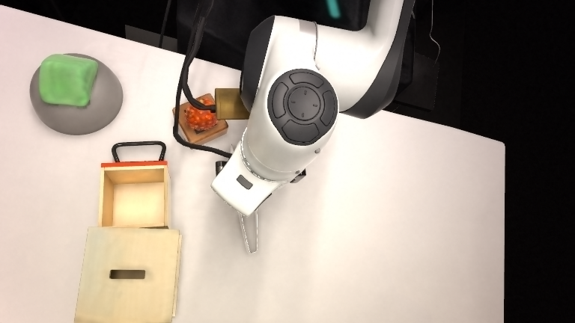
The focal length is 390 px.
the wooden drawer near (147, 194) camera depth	77 cm
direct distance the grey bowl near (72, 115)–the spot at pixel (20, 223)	22 cm
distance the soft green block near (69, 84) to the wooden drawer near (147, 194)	24 cm
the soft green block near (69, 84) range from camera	70 cm
